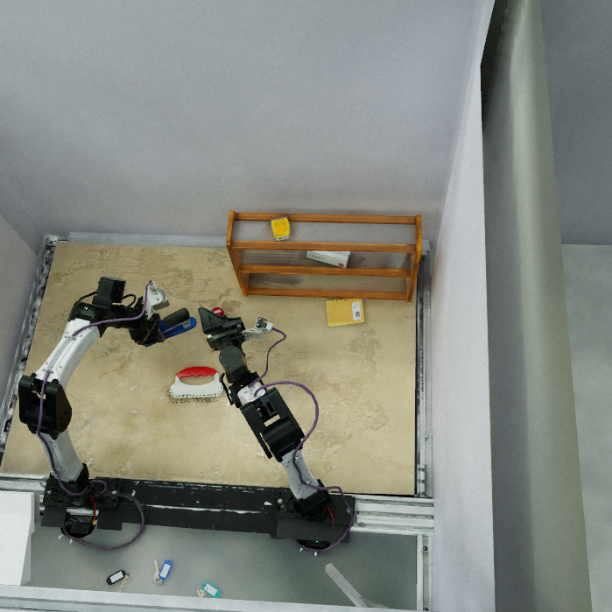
Relative to the camera, the wooden rack at [390, 257] sits at a depth of 1.94m.
The camera sees the keyring holder at [179, 390] at a depth of 1.99m.
Measured from the camera, the yellow notebook at [335, 310] is 2.05m away.
The camera sees the point at [306, 453] at a depth of 1.89m.
From the camera's viewpoint, the farther of the point at [214, 133] and the point at [260, 291] is the point at [260, 291].
The point at [341, 158] is at a depth of 1.80m.
In terms of distance to the camera, between the point at [609, 174] and the point at [394, 77] the larger belongs to the point at [609, 174].
The estimated distance from the wooden rack at [390, 257] to the keyring holder at [179, 390] is 0.68m.
